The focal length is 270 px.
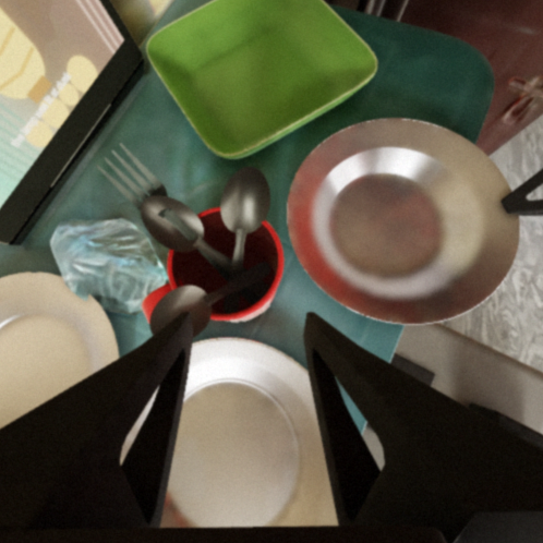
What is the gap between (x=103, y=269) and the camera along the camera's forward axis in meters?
0.26

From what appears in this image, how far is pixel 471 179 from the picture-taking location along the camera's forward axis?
0.910 feet

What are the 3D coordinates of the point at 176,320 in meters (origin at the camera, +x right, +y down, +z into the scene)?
(-0.036, 0.018, 0.095)

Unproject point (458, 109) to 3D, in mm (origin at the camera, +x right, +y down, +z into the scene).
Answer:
(214, -190, 327)

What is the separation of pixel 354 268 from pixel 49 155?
0.35 metres

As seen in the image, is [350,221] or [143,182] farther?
[350,221]

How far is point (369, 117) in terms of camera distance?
326 millimetres

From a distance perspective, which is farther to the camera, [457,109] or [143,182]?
[457,109]

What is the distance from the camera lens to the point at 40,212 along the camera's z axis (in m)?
0.29

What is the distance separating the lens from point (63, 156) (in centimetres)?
27.6

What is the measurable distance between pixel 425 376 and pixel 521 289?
1.798ft

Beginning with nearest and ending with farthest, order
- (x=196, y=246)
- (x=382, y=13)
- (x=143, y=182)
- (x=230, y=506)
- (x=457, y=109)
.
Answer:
(x=143, y=182) → (x=196, y=246) → (x=230, y=506) → (x=457, y=109) → (x=382, y=13)

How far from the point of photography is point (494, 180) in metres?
0.27

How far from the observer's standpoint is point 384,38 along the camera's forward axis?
13.85 inches

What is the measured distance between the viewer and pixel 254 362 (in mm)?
249

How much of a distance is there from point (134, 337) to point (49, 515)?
0.865 ft

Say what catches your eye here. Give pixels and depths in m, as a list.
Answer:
- clear blue plastic bag (96, 269): 0.254 m
- metal fork (141, 181): 0.167 m
- silver plate (384, 252): 0.286 m
- green square tray (226, 67): 0.338 m
- metal spoon (188, 294): 0.175 m

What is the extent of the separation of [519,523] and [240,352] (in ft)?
0.73
